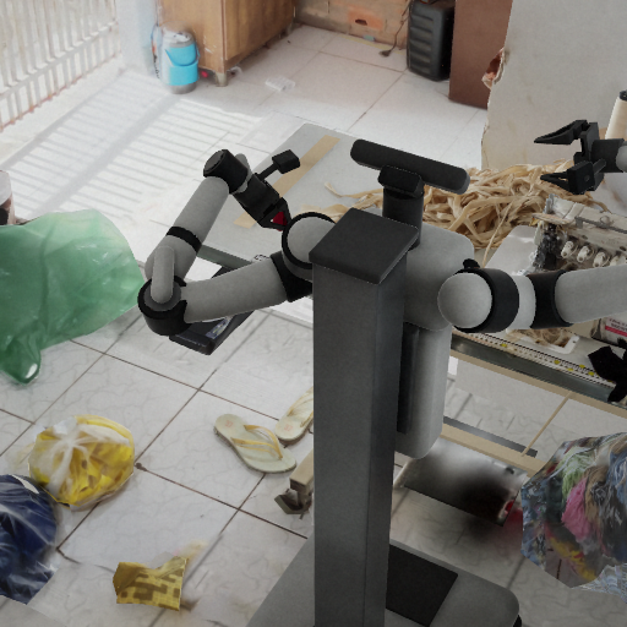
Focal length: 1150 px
What's the distance to the yellow checked cloth located at [164, 570] from the camera position?
a: 566 centimeters b: 263 centimeters c: 1219 centimeters
-> b
What's the distance to the spot at [377, 468] from the camera position?
a: 614 centimeters b: 181 centimeters c: 334 centimeters d: 1130 centimeters
-> b
What's the distance to the flat tan strip located at [323, 147] from the camera position?
a: 389 centimeters b: 267 centimeters c: 566 centimeters
-> b
What's the distance to the spot at [390, 148] from the camera position?
a: 165 centimeters b: 115 centimeters
-> a
